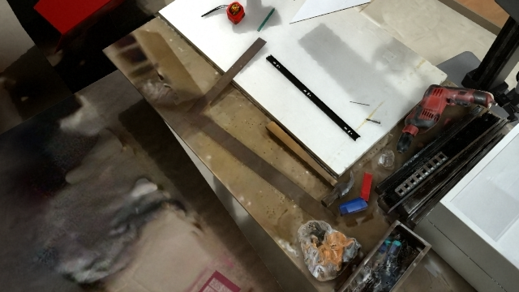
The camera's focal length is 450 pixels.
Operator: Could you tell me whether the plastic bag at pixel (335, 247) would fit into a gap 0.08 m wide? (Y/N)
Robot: N
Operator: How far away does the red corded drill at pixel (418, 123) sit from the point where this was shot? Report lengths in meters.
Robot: 1.41 m
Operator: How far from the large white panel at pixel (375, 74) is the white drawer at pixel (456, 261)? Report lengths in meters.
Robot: 0.67 m
